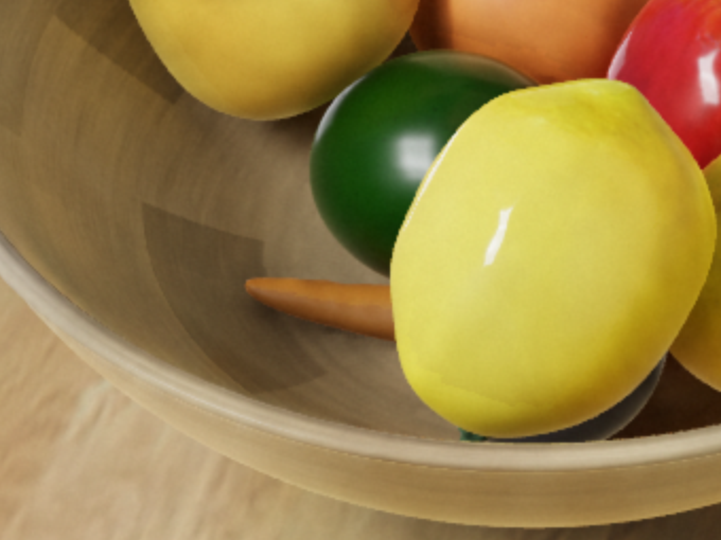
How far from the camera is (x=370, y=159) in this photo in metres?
0.658

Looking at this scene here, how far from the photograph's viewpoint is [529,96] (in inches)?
22.13

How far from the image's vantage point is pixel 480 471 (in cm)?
52.3

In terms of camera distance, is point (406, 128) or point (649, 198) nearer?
point (649, 198)

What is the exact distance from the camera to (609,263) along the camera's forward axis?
54.4 cm

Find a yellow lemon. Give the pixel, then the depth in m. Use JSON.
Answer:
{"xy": [505, 242], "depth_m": 0.544}

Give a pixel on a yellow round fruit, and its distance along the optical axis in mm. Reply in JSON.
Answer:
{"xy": [289, 7], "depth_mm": 660}

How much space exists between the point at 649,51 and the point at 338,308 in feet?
0.349

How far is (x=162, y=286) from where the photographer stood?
661 mm

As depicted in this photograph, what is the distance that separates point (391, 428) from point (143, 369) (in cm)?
11.5

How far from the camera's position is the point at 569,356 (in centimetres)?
54.9

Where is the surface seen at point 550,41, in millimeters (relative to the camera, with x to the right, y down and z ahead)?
(51, -62, 683)

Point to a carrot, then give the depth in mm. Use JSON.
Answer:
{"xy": [323, 301], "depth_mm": 672}

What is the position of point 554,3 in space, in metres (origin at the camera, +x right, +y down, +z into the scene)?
(0.052, -0.072, 0.680)

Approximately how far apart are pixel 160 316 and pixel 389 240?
0.064 meters

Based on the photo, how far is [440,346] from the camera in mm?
554

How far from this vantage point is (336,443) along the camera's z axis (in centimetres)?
52.7

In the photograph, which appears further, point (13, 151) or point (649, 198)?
point (13, 151)

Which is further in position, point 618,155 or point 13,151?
point 13,151

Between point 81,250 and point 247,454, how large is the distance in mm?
106
